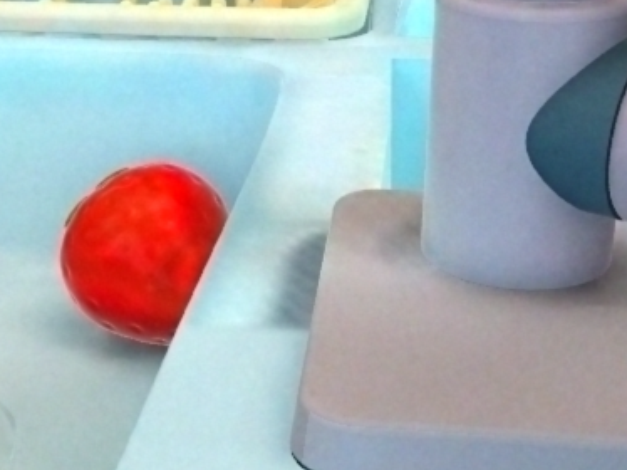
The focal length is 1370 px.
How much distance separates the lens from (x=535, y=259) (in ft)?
0.636

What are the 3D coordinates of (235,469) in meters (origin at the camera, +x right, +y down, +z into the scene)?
(-0.009, 0.028, 0.167)

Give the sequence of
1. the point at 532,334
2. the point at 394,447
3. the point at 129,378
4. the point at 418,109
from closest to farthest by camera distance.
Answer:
1. the point at 394,447
2. the point at 532,334
3. the point at 129,378
4. the point at 418,109

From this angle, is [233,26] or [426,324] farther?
[233,26]

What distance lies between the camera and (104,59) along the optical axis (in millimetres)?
343

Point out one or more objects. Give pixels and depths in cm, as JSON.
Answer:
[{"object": "gray faucet spout", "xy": [580, 158], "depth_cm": 18.3}]

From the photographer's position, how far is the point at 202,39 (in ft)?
1.140

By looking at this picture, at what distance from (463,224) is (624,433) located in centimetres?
4.5

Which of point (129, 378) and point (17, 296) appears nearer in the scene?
point (129, 378)

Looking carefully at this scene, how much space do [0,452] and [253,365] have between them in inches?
4.21

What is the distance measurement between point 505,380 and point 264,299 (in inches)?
1.97

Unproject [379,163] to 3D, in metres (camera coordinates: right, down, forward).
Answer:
(0.013, -0.014, 0.266)

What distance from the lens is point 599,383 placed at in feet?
0.564

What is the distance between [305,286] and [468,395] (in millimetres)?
52

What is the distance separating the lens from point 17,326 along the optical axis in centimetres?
32.7

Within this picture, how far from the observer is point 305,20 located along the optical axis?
344 millimetres

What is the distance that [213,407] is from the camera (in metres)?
0.180

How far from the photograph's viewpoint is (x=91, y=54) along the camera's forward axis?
34.4 cm
